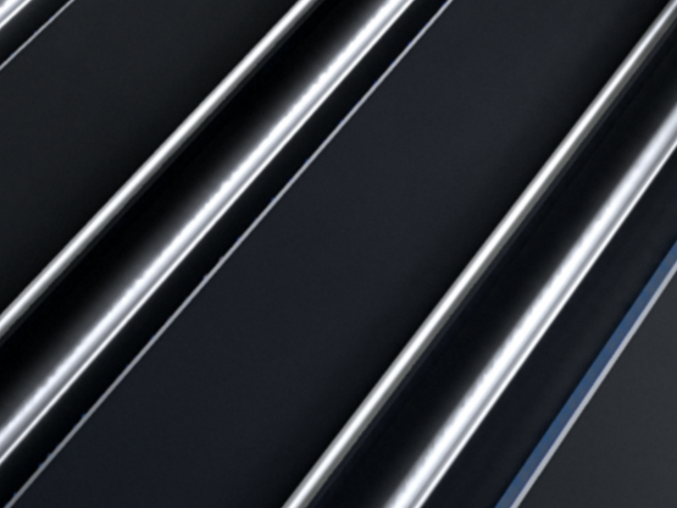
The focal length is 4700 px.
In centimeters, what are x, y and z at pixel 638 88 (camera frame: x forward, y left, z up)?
(66.1, -4.2, 2.3)

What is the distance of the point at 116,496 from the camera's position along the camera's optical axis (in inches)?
21.42

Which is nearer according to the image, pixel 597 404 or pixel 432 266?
pixel 597 404

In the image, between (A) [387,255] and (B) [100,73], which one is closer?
(A) [387,255]

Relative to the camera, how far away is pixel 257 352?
1.898 feet

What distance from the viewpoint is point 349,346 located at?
58.6 cm

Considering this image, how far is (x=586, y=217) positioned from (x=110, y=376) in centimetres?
7.8

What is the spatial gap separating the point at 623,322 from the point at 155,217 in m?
0.066

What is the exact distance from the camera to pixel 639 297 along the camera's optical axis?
0.611 m

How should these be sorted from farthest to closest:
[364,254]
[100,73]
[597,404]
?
[100,73] > [364,254] > [597,404]

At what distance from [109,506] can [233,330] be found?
0.046m

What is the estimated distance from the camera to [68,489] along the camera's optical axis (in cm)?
54.2

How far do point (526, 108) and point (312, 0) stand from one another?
1.81 inches

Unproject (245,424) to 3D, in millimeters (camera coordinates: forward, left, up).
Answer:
(565, 11, -20)

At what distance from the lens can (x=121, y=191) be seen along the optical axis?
62.4 cm

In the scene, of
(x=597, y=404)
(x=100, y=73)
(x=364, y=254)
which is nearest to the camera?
(x=597, y=404)

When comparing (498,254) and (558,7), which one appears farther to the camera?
(558,7)

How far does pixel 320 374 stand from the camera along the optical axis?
57.9cm

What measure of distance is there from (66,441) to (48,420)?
2.2 centimetres

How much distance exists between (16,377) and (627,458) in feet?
0.267

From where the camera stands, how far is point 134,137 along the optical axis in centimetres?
64.4

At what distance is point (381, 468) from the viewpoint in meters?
0.564

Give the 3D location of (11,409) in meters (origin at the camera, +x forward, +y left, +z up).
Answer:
(0.579, 0.040, -0.019)
